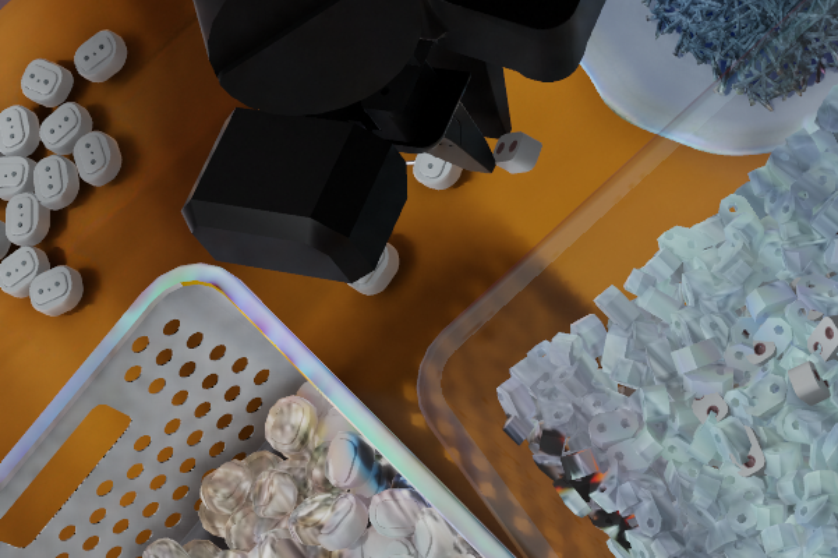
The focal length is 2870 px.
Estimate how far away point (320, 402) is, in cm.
113.0
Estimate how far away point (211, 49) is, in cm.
74.6
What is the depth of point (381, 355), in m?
1.141
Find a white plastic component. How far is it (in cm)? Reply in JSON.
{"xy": [60, 172], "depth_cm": 122.1}
